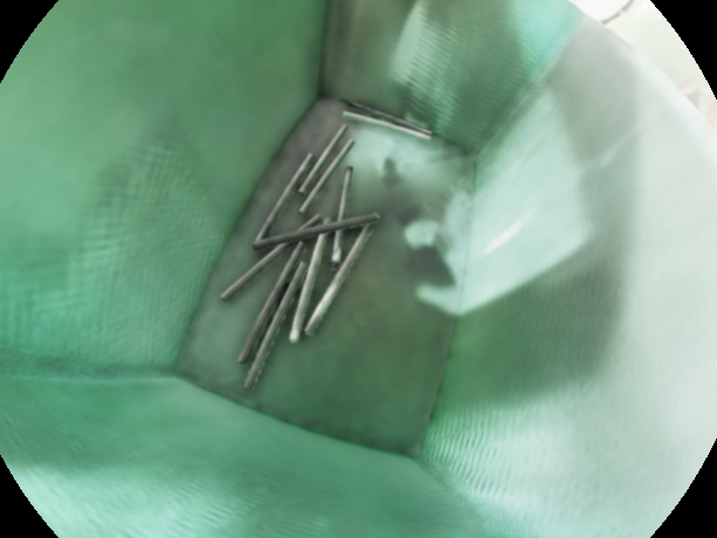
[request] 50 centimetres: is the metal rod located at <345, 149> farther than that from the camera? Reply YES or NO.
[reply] NO
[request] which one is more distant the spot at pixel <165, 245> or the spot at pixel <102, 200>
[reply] The spot at pixel <165, 245> is further away.
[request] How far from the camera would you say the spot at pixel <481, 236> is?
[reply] 19.4 centimetres from the camera.
